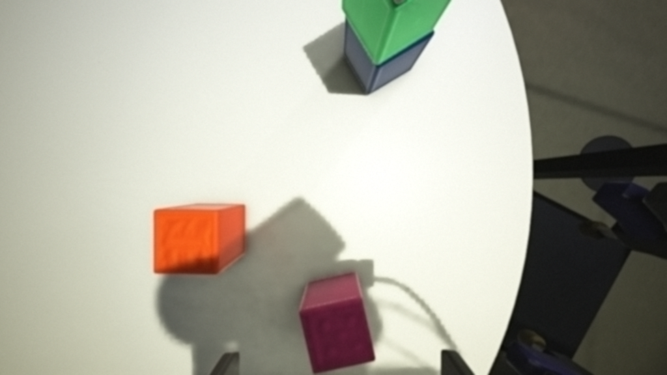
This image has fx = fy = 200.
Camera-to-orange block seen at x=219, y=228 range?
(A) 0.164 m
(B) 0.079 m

(A) 0.164 m

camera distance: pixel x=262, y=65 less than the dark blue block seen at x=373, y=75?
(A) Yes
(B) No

(B) No

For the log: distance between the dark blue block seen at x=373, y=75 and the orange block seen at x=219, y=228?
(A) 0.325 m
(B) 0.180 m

(B) 0.180 m

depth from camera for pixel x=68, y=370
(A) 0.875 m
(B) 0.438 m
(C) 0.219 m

(C) 0.219 m

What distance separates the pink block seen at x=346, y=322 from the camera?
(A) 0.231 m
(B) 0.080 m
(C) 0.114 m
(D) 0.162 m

(D) 0.162 m

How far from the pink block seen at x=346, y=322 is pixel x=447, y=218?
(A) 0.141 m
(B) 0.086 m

(A) 0.141 m

